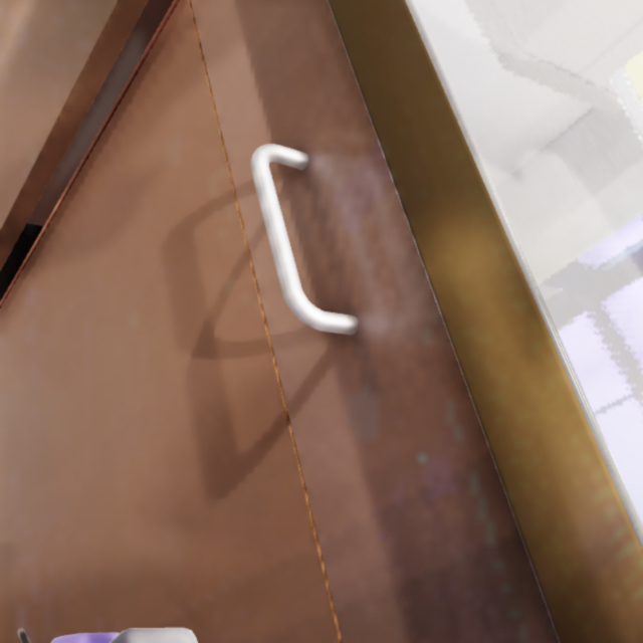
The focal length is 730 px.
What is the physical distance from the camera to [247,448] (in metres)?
0.386

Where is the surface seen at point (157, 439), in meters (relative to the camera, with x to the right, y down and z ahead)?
(-0.105, 0.075, 0.468)

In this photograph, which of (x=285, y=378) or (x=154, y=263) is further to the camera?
(x=154, y=263)

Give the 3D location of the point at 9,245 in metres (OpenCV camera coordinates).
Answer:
(-0.304, -0.074, 0.714)

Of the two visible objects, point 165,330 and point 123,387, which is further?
point 123,387

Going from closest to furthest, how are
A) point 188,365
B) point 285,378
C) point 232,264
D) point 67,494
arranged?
point 285,378, point 232,264, point 188,365, point 67,494

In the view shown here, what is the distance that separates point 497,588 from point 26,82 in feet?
2.032

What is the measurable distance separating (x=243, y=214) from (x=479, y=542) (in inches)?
9.00

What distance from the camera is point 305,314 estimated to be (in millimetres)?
313

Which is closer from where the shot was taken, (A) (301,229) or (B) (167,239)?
(A) (301,229)

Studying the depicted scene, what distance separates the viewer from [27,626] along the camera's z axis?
617 mm

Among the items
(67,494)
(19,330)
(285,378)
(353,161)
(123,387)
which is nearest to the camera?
(353,161)

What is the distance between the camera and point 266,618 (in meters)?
0.357

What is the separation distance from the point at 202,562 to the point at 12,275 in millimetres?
501

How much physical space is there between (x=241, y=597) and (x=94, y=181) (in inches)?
14.65

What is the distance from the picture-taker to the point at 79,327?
0.595 m

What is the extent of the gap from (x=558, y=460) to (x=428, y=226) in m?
0.098

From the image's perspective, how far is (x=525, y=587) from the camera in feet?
0.808

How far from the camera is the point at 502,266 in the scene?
0.243m

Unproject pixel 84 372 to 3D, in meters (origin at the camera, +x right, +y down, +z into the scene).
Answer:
(-0.186, 0.040, 0.576)

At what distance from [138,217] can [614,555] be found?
1.353 feet

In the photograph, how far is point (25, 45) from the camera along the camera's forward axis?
0.691 meters

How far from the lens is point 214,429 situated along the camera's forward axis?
0.414 metres
